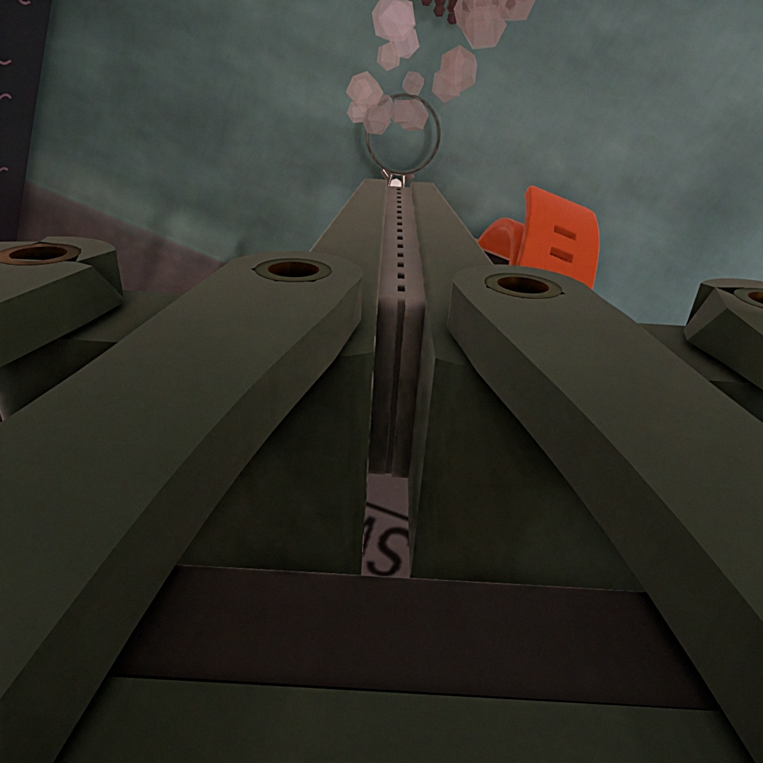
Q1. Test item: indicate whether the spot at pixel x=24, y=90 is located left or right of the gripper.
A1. Left.

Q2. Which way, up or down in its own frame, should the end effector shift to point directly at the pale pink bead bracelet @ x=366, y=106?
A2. Up.

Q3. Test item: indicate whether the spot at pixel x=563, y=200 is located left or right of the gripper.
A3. Right.

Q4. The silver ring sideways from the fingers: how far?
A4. Right 0.1 in.

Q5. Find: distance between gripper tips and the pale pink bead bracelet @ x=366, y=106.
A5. 1.6 in.

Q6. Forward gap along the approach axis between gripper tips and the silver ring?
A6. 1.6 in.

